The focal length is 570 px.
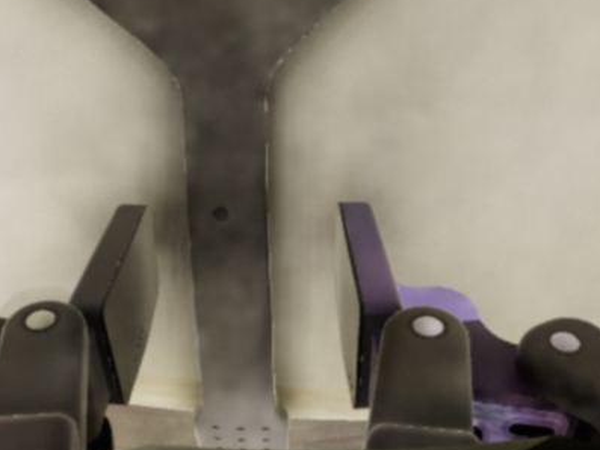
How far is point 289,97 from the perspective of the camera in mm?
110

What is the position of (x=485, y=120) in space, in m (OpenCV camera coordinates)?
(0.039, -0.021, 0.114)

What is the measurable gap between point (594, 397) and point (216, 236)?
7.6cm

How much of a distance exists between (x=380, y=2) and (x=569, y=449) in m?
0.10

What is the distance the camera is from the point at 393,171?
119mm

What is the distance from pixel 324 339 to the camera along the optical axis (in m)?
0.14

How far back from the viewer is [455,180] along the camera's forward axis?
4.74 inches

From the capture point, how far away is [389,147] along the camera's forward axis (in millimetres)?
116

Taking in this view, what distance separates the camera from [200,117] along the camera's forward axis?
0.334ft

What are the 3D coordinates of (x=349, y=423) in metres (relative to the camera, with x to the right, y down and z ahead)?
(0.072, 0.285, 0.785)

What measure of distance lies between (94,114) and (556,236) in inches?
4.28

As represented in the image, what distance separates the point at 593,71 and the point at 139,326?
0.348 ft

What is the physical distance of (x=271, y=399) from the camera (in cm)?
13.8

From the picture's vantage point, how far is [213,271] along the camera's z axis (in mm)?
117

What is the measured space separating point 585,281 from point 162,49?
0.381 feet

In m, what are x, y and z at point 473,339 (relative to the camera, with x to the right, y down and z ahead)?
(0.025, 0.017, 0.079)

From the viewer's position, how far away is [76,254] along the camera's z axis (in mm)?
126
